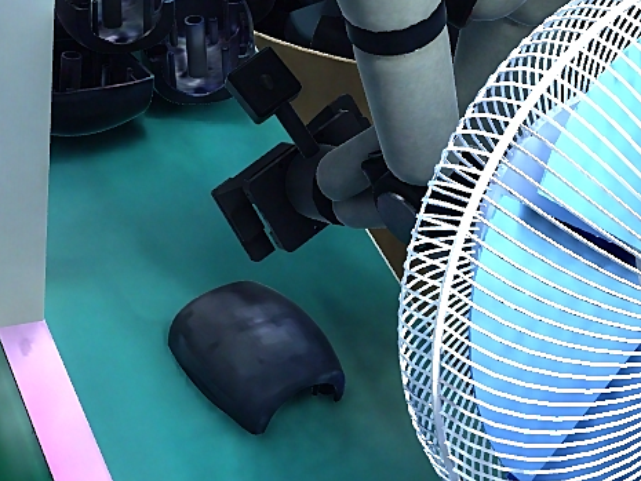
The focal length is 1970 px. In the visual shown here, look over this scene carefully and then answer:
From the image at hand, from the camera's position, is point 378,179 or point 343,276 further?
point 343,276

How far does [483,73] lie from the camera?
1.557 m

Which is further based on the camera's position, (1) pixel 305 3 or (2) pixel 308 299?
(1) pixel 305 3

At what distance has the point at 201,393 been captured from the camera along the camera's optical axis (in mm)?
1520

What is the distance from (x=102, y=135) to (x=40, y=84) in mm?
344

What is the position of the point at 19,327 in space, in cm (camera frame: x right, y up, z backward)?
(-23.7, -6.8, -155.0)

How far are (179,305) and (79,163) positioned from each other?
19.9cm

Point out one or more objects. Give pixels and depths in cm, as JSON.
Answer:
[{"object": "white electric fan", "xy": [585, 251], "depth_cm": 119.3}]

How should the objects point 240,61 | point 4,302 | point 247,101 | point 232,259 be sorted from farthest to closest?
point 240,61 > point 232,259 > point 4,302 > point 247,101

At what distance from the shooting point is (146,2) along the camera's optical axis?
5.735 ft

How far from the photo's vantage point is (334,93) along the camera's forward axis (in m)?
2.081

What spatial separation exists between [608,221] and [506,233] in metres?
0.066

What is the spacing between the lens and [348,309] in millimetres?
1619

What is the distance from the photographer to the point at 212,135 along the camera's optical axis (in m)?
1.778

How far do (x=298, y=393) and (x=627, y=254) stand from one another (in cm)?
39.1

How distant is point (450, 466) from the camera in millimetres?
1170

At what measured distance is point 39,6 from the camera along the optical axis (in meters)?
1.369

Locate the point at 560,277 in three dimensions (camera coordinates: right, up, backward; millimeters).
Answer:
(144, -22, -1181)
